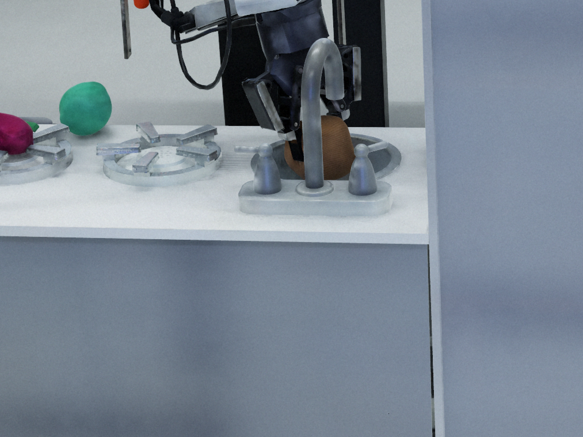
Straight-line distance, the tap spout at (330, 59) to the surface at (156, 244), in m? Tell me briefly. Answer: Best guess: 0.26 metres.
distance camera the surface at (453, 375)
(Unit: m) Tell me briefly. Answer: Around 2.05 metres.
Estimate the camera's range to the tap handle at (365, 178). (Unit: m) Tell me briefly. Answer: Close to 2.03 metres.
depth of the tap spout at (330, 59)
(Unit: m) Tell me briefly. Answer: Roughly 2.07 metres.
